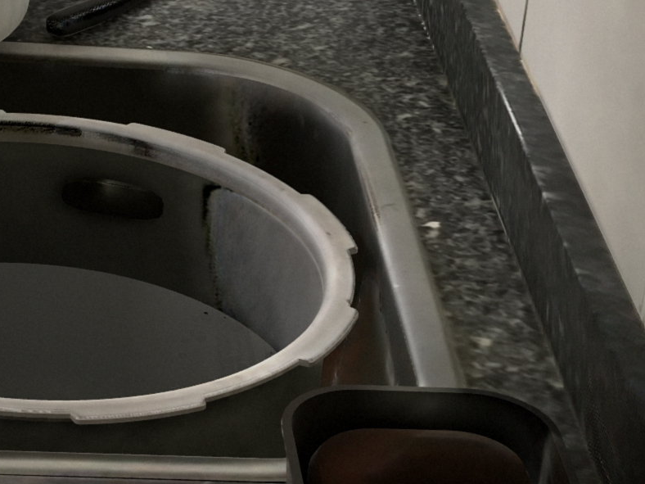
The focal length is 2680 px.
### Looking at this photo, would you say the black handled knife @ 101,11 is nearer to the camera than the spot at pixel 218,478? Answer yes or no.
no

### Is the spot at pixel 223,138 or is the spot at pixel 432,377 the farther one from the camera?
spot at pixel 223,138

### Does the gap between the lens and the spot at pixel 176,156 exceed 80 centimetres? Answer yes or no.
yes

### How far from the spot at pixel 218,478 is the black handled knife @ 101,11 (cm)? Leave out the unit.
49

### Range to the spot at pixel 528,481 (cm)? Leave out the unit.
109

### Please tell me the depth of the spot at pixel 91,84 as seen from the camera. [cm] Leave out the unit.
152

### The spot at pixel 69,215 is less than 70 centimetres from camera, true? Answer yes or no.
no

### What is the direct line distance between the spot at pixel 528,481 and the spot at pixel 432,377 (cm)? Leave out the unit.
14

